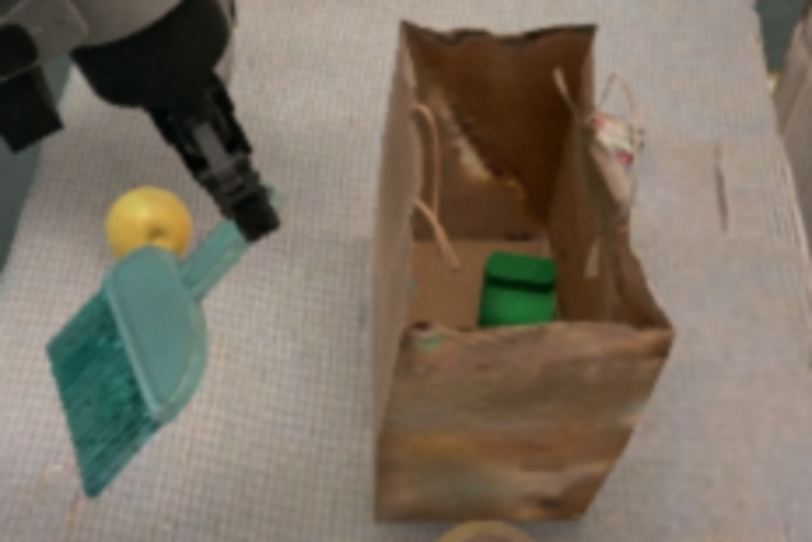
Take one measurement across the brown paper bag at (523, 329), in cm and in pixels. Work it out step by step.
Physical size: about 37.8 cm
Edge pixels: (523, 31), (523, 520)
Size in the image = 520 - 31 = 489 px
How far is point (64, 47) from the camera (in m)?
0.530
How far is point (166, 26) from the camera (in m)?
0.546
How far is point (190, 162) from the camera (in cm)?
61.7
